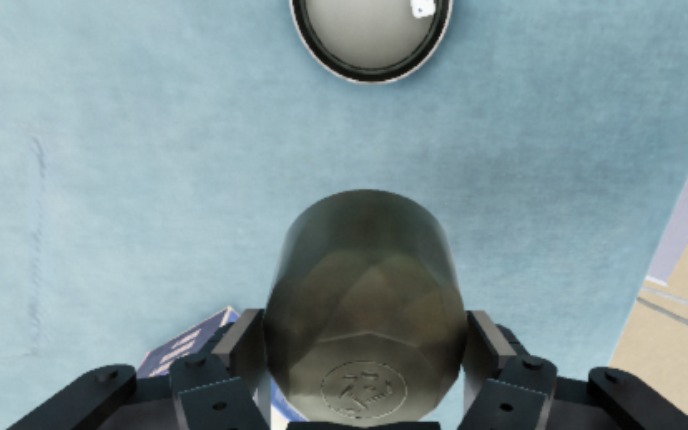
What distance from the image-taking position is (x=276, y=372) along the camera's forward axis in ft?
0.425

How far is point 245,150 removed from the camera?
11.03 inches

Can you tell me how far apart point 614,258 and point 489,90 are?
0.544 ft

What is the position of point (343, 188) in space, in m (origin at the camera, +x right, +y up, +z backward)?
(0.002, 0.017, -0.288)

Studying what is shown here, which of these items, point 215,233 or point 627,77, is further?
point 215,233

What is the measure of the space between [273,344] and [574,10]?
235 millimetres

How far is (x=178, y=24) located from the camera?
0.248 meters

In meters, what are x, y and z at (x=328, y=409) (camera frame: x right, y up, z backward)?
(-0.004, -0.061, -0.131)

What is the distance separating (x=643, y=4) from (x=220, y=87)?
245 mm

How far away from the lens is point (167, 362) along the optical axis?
331 millimetres

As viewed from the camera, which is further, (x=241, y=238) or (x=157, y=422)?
(x=241, y=238)

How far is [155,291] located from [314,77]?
8.26 inches

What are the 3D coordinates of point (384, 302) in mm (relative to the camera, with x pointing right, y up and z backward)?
(12, -25, -118)

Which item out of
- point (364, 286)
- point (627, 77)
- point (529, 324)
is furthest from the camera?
point (529, 324)

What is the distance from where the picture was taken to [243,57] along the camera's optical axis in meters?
0.254

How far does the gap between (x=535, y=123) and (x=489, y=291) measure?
134 mm

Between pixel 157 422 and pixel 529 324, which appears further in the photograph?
pixel 529 324

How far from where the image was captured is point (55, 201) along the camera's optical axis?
30.8cm

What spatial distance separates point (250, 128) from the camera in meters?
0.273

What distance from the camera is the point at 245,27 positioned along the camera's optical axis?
0.246 meters

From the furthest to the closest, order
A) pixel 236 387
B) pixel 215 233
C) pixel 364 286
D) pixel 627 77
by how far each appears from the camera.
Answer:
pixel 215 233 > pixel 627 77 > pixel 364 286 > pixel 236 387

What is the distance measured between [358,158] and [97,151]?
6.60 inches

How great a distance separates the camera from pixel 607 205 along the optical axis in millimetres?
280
